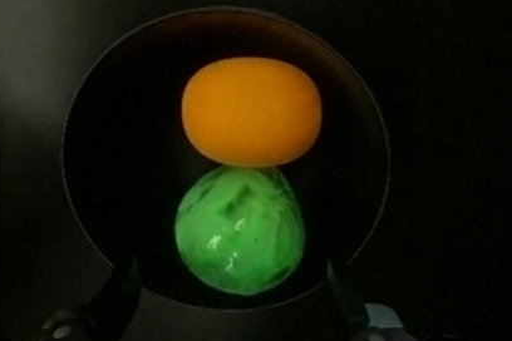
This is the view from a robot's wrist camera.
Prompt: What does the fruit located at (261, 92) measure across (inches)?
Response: 2.7

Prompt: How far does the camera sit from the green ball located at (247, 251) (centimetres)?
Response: 16.1

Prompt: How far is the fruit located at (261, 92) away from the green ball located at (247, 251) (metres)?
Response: 0.077

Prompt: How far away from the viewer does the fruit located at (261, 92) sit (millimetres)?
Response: 146

